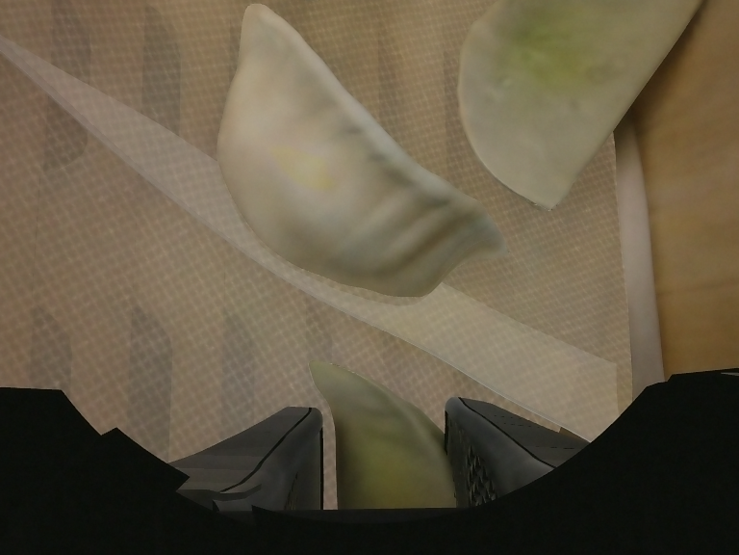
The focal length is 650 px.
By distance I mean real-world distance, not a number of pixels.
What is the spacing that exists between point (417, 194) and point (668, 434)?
76 mm

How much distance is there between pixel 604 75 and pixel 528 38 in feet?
0.051

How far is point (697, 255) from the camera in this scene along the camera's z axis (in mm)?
118

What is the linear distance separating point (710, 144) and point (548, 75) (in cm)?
3.3

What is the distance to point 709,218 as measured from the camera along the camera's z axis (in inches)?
4.60

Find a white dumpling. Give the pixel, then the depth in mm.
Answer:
(344, 170), 90 mm

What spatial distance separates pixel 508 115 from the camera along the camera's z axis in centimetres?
11.1

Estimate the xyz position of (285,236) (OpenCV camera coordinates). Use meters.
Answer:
(-0.013, -0.006, 0.100)

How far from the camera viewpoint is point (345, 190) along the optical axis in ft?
0.296

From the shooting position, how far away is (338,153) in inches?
3.54

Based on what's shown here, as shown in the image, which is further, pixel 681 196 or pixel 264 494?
pixel 681 196

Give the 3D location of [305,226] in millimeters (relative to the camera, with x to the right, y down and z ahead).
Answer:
(-9, -7, 95)

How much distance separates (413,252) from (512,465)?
0.043m

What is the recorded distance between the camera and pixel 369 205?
0.300ft

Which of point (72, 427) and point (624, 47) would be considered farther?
point (624, 47)

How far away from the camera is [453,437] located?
0.302 feet

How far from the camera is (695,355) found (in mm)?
111

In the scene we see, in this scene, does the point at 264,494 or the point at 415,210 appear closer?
the point at 264,494
